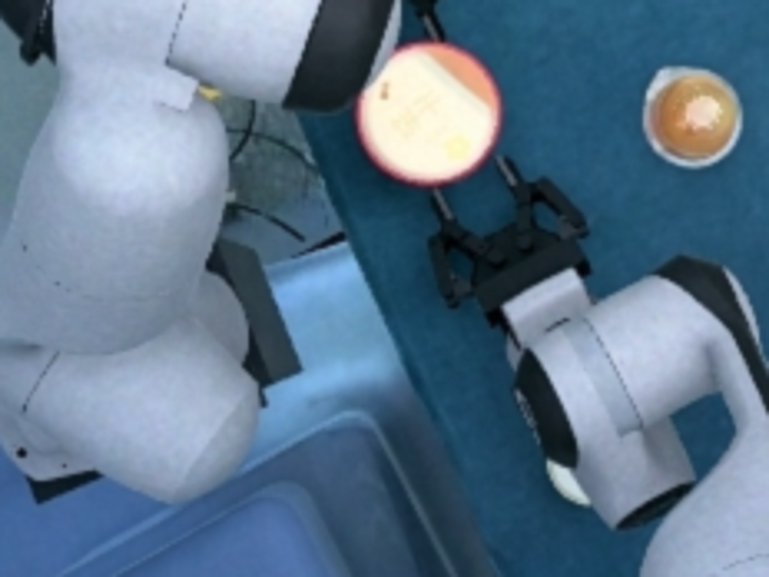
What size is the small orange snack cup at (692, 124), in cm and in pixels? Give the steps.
True span ~ 9.1 cm
Edge pixels: (692, 69), (692, 168)
Span in pixels = 168 - 69 = 99 px
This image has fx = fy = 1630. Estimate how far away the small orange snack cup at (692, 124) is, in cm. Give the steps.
Depth = focal length * true span / span in pixels = 1630 * 9.1 / 99 = 149.8 cm
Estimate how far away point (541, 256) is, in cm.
127.4
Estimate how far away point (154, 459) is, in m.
1.019
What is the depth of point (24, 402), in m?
1.025
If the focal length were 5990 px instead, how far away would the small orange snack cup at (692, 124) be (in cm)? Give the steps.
Depth = focal length * true span / span in pixels = 5990 * 9.1 / 99 = 550.6 cm
